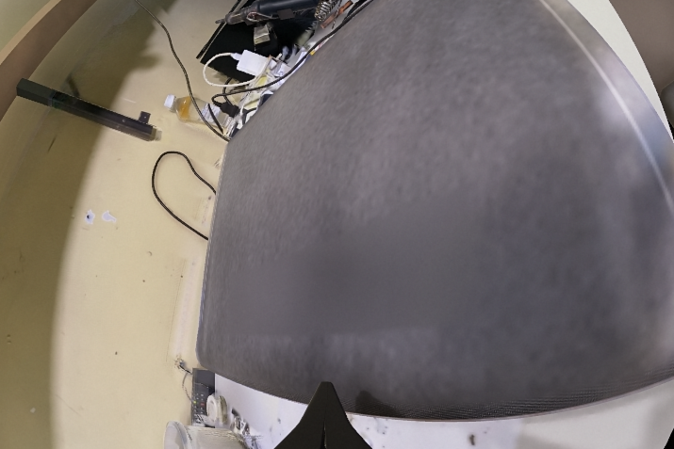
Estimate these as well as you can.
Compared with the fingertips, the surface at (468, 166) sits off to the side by 5 centimeters to the right.
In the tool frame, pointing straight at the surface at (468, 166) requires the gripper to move up.
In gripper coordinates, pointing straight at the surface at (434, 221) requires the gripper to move up.
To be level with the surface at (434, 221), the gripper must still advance 2 centimeters.
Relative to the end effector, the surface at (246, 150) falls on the left.
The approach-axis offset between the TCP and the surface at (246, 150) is 22 centimeters.
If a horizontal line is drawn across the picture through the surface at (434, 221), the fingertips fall below it.
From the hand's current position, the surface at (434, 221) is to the right.
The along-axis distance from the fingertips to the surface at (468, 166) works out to 2 centimeters.
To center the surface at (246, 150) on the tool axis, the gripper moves 8 centimeters to the left and 8 centimeters up.
